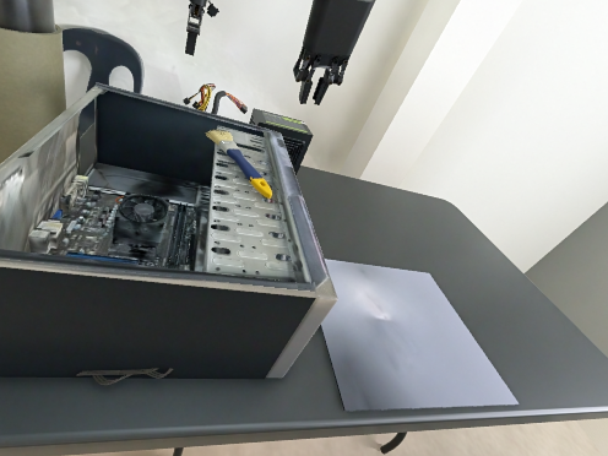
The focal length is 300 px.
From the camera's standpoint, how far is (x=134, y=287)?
24.7 cm

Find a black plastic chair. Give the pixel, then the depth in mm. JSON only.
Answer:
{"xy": [102, 50], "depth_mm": 1112}

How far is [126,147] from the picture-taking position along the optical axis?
566mm

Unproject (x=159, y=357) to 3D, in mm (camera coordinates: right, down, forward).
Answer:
(-159, 139, 325)

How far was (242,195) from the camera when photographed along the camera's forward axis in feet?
1.357

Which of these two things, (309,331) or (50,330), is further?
(309,331)

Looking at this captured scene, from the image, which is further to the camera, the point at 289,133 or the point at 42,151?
the point at 289,133

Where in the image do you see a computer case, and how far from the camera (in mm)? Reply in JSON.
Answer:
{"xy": [43, 242], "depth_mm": 372}

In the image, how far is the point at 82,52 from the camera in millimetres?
1094

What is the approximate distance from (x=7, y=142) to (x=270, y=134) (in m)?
0.504

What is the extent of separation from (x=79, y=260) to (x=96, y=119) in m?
0.415

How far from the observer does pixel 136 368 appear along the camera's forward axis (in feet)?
1.086

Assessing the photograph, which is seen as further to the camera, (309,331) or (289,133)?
(289,133)

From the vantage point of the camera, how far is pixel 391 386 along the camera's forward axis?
1.560 feet

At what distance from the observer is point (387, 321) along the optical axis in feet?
1.882

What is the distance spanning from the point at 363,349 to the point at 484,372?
9.36 inches

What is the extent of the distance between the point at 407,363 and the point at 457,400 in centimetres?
8.4

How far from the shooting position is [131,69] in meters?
1.130

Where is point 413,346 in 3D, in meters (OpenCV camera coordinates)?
(0.184, 0.200, 0.554)
